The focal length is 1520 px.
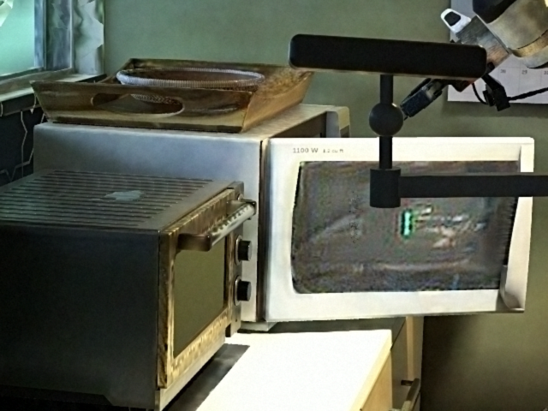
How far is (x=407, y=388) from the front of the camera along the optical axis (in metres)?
2.72

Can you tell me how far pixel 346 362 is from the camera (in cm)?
221.5

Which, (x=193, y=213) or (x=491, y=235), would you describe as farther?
(x=491, y=235)

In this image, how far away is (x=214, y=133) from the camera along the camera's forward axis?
2.36 metres

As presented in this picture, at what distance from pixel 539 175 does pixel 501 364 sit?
1.62 metres

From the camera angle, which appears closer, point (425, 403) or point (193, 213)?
point (193, 213)

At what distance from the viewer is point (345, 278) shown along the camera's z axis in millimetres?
2358

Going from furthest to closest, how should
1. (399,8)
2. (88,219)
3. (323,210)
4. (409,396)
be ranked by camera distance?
(399,8), (409,396), (323,210), (88,219)

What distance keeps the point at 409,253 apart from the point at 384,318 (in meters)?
0.15

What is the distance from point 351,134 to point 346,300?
619 mm

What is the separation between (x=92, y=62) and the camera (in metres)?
2.99

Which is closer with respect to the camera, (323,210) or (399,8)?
(323,210)

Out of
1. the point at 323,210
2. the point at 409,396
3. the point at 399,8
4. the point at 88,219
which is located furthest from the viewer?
the point at 399,8

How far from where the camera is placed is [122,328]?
6.115 feet

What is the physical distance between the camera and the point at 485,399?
116.18 inches

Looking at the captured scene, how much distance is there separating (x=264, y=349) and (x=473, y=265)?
1.236 ft

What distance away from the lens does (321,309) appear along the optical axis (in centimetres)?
236.3

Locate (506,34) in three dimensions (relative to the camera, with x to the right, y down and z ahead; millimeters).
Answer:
(364, -267, 2386)

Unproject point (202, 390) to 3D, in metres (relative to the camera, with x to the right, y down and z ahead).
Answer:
(-0.096, 0.250, 2.054)

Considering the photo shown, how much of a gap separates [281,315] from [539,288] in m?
0.73

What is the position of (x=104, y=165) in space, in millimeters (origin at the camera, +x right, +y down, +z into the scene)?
(-264, -62, 2371)

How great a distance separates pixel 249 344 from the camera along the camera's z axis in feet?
7.54

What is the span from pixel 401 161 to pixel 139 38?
0.81 metres
